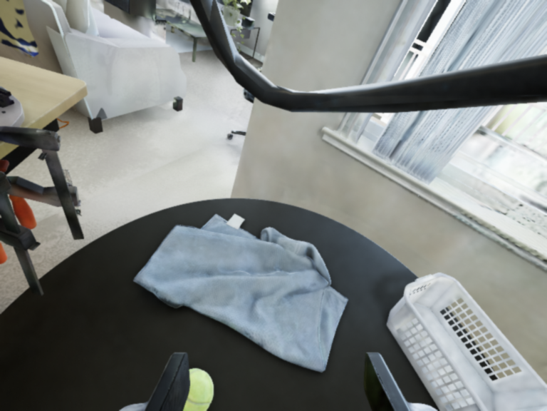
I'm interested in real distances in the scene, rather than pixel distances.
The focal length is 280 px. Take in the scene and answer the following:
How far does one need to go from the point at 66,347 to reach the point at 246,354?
305 millimetres

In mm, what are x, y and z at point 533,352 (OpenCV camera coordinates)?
(994, 561, 1061)

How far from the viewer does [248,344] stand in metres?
0.544

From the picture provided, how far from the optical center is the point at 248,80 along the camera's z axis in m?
0.060

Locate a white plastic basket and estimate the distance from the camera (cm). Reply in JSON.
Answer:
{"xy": [419, 309], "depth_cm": 72.6}

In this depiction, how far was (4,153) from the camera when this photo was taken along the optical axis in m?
0.410

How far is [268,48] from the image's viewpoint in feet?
3.436

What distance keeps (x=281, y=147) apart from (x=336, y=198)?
33.0 cm

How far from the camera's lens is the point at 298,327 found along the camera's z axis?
0.583 meters

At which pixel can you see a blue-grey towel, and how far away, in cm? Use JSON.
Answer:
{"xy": [220, 285], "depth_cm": 59.3}

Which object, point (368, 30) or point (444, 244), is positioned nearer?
point (368, 30)

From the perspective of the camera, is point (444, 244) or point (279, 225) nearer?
point (279, 225)

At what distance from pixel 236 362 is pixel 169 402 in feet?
1.513

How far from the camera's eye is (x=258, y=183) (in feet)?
4.610

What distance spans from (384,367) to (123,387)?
48.5cm

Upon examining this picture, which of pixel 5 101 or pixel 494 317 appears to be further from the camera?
pixel 494 317

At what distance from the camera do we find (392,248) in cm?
117.3

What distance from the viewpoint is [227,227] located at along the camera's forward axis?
0.733 meters

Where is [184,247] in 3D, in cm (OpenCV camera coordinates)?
(-20.3, 9.7, 63.5)
